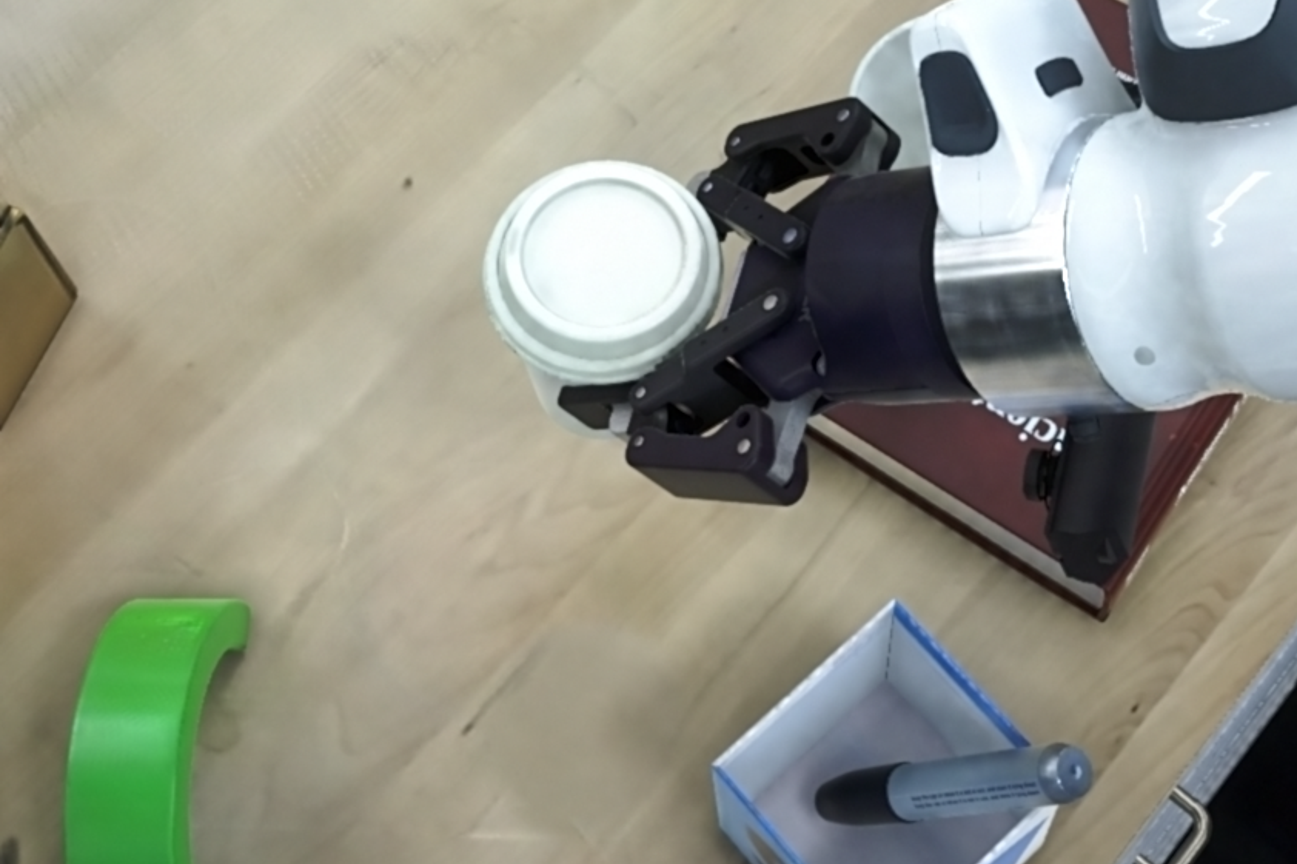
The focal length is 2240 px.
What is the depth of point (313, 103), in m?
1.034
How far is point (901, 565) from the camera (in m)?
0.925
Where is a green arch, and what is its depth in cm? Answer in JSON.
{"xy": [148, 730], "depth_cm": 82.6}
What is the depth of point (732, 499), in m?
0.727
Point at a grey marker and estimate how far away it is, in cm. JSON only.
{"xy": [960, 778], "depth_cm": 79.7}
